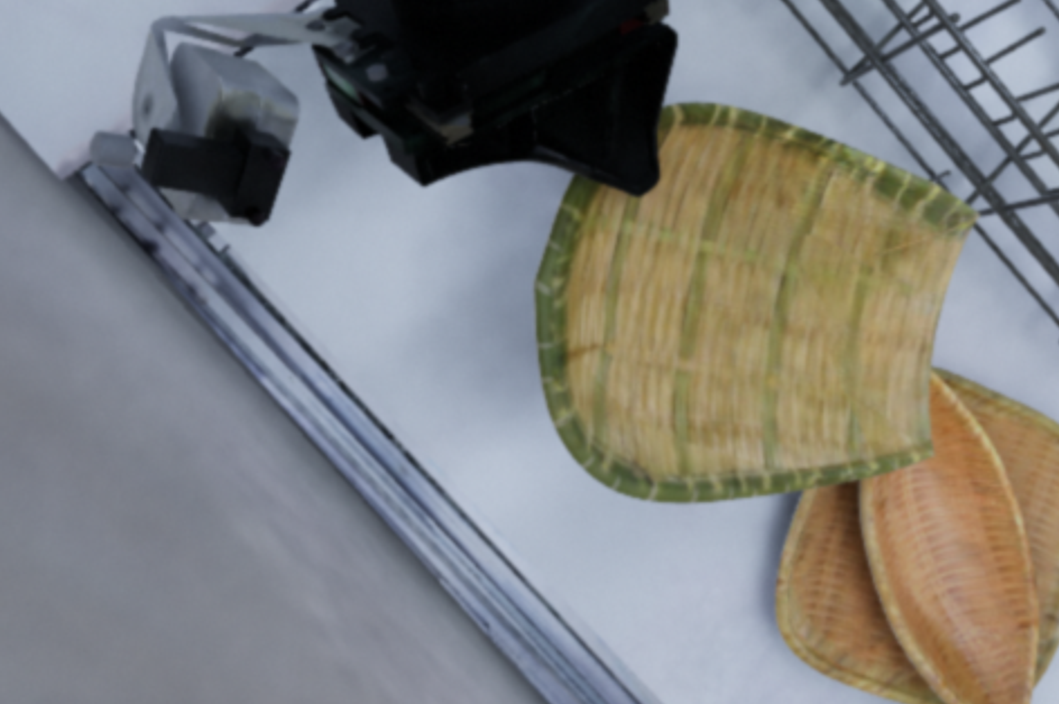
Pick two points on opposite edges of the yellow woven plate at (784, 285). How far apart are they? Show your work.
Real size ≈ 16.7 cm
Opposite edges: (708, 502), (780, 121)
Size in the image = sqrt((780 - 708)^2 + (502 - 121)^2) = 388 px
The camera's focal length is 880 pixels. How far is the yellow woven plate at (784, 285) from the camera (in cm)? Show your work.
Distance = focal length * real size / size in the image = 880 * 16.7 / 388 = 37.9 cm
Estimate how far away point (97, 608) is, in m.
0.209
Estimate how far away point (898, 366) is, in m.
0.441
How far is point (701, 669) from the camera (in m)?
0.544
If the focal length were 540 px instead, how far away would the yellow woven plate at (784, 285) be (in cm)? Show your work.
Distance = focal length * real size / size in the image = 540 * 16.7 / 388 = 23.2 cm
